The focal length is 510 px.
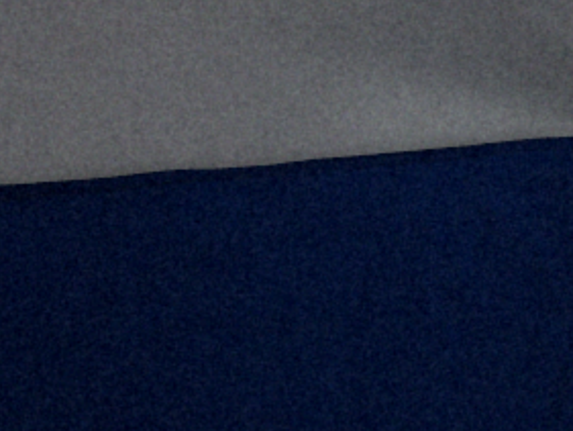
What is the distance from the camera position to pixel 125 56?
29.3 cm

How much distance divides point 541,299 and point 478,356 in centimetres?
4.4

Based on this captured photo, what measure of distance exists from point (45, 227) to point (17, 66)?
92 millimetres

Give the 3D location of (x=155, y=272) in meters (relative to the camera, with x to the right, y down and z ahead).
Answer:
(-0.053, 0.022, 0.254)

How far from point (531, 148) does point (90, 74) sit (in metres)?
0.239

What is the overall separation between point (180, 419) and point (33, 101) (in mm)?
168

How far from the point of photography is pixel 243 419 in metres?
0.234

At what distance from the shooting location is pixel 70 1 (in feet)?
0.999

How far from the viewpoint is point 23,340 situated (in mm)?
248

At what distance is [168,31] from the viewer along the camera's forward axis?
0.298 metres

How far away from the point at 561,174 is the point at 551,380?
108 millimetres

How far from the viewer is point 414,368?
0.777 feet

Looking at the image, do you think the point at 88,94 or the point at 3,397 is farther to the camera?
the point at 88,94

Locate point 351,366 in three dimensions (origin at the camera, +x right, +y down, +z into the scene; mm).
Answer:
(32, 64, 238)

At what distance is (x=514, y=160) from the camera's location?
263mm

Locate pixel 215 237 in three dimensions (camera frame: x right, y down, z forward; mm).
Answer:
(-29, 8, 258)

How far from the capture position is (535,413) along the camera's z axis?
0.750 ft

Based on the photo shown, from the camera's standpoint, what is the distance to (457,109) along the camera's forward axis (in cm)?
28.1
